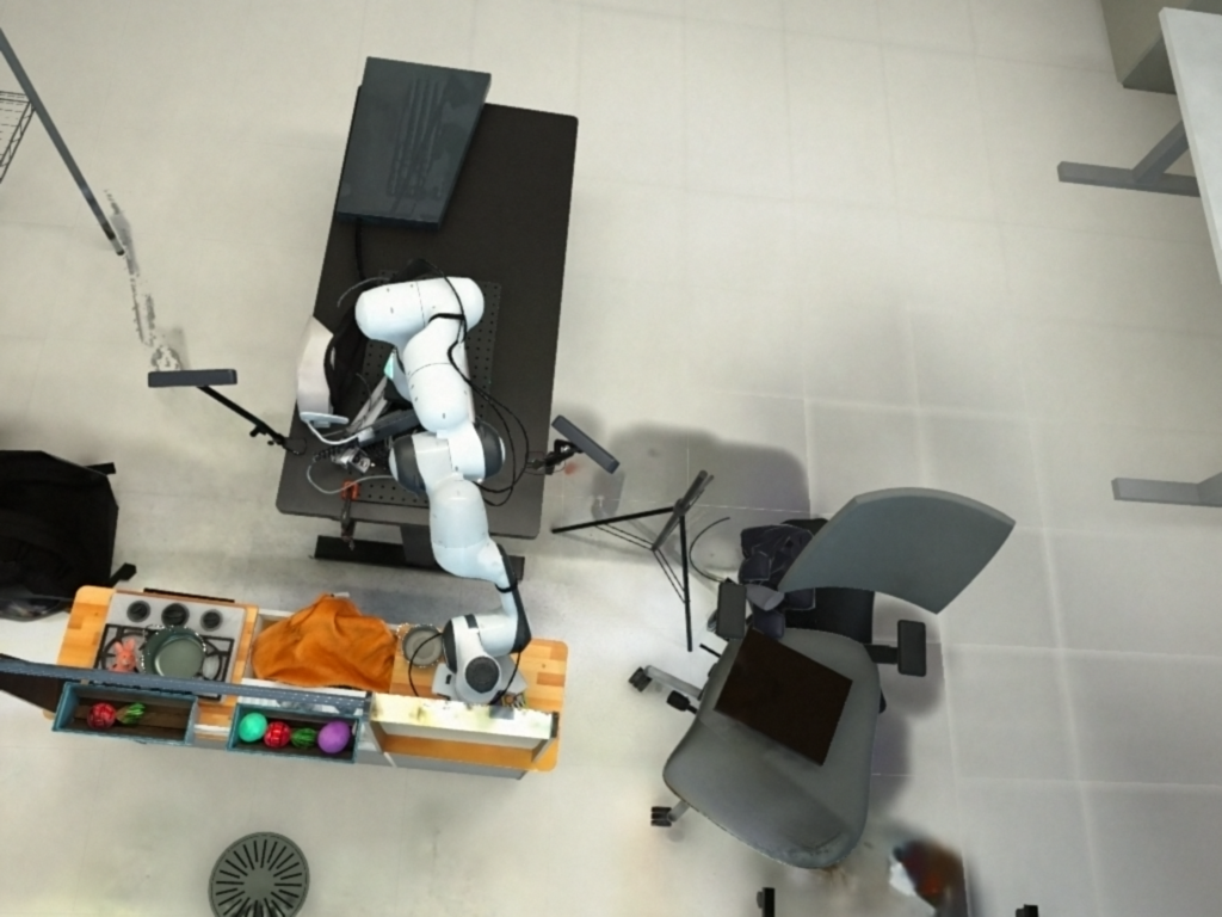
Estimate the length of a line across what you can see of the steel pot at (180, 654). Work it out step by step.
Physical span ≈ 13.6 cm
Edge pixels: (143, 647), (207, 654)
Span in pixels = √((207 − 143)² + (654 − 647)²) = 64 px
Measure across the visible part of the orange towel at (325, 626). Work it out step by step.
Physical span ≈ 22.0 cm
Edge pixels: (321, 686), (328, 594)
Span in pixels = √((328 − 321)² + (686 − 594)²) = 92 px
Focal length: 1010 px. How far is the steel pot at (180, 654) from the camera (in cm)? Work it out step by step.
Distance from the camera = focal length × physical span / span in pixels = 1010 × 13.6 / 64 = 214.6 cm
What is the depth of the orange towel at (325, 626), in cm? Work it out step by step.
Distance from the camera = focal length × physical span / span in pixels = 1010 × 22.0 / 92 = 241.5 cm
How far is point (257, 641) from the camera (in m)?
2.321
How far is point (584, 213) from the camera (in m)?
3.519
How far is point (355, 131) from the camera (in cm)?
261.1
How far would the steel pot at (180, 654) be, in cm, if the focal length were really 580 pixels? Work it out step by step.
Distance from the camera = focal length × physical span / span in pixels = 580 × 13.6 / 64 = 123.2 cm
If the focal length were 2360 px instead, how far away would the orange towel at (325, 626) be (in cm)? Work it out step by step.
Distance from the camera = focal length × physical span / span in pixels = 2360 × 22.0 / 92 = 564.3 cm
